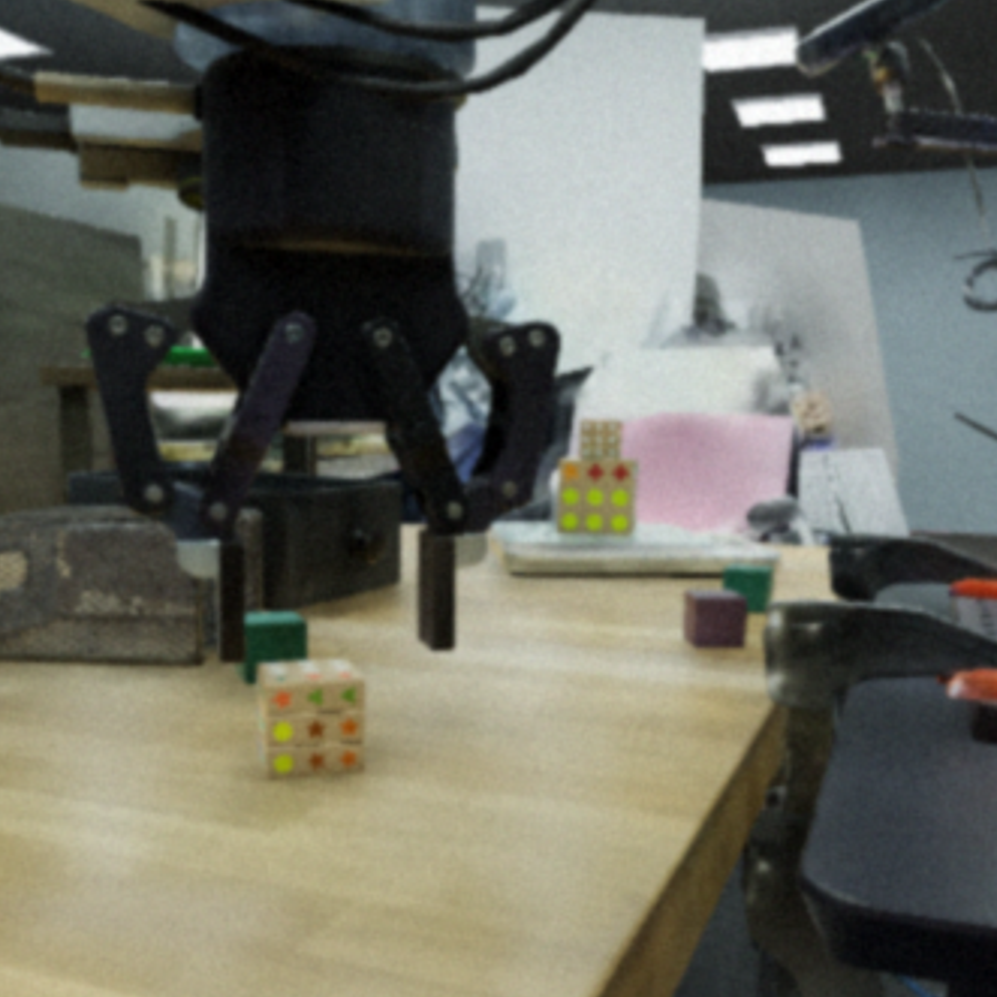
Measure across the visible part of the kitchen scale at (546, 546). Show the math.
True span ≈ 20.8 cm
Opposite edges: (490, 549), (773, 549)
Span in the image = 773 - 490 = 283 px
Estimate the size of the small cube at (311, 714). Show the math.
True span ≈ 3.7 cm
Opposite edges: (309, 660), (314, 776)
Span in the image = sqrt((314 - 309)^2 + (776 - 660)^2) = 116 px
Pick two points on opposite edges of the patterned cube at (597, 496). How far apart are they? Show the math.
True span ≈ 5.7 cm
Opposite edges: (557, 496), (634, 496)
Span in the image = 634 - 557 = 77 px
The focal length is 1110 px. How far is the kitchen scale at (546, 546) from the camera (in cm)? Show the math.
Distance = focal length * true span / span in the image = 1110 * 20.8 / 283 = 81.6 cm
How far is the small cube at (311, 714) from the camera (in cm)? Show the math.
Distance = focal length * true span / span in the image = 1110 * 3.7 / 116 = 35.4 cm
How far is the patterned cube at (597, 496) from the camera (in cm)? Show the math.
Distance = focal length * true span / span in the image = 1110 * 5.7 / 77 = 82.2 cm
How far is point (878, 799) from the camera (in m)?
0.327
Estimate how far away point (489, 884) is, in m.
0.262
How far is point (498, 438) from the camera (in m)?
0.371
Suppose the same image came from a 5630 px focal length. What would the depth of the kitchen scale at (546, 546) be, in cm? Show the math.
Distance = focal length * true span / span in the image = 5630 * 20.8 / 283 = 413.8 cm
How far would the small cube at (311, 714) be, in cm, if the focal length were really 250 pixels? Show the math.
Distance = focal length * true span / span in the image = 250 * 3.7 / 116 = 8.0 cm
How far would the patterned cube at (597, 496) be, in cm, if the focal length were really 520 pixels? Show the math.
Distance = focal length * true span / span in the image = 520 * 5.7 / 77 = 38.5 cm
